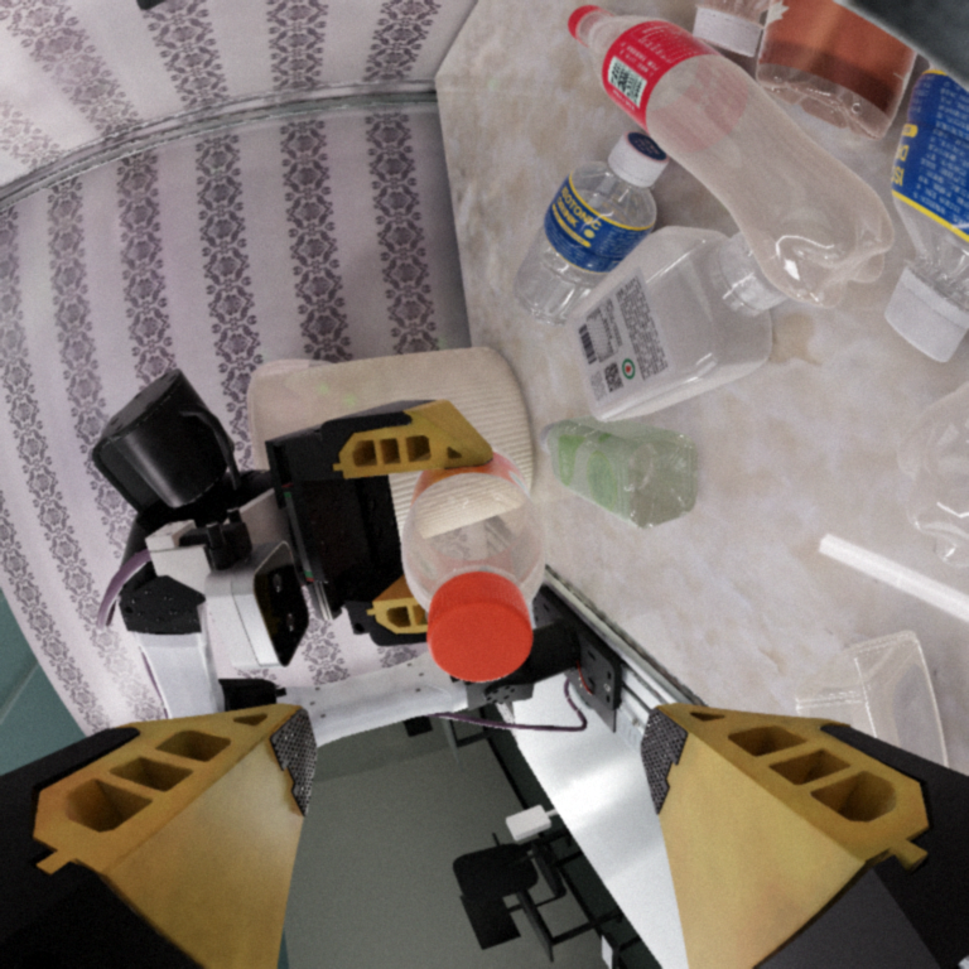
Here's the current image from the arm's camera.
(1) how far ahead along the gripper direction is the plastic bottle near (657, 481)
Report lengths in centimetres. Digits only.
Solution: 20
(2) Along the approach axis only, how far from the fingertips to the plastic soda bottle near (699, 91)? Report lengths in centimetres. Digits only.
Solution: 10
(3) Give me the in-plane correction for aiming the gripper at the plastic bottle near (657, 481). Report lengths in centimetres.
Solution: right 11, then up 0
(4) How far to the side of the end effector does the spot at pixel (943, 308) lie? Report lengths in centimetres.
Solution: right 14
(5) How should the TCP move, along its own three axes, to reach the clear plastic bottle near (659, 302)? Report lengths in centimetres.
Solution: right 9, then up 10, then forward 16
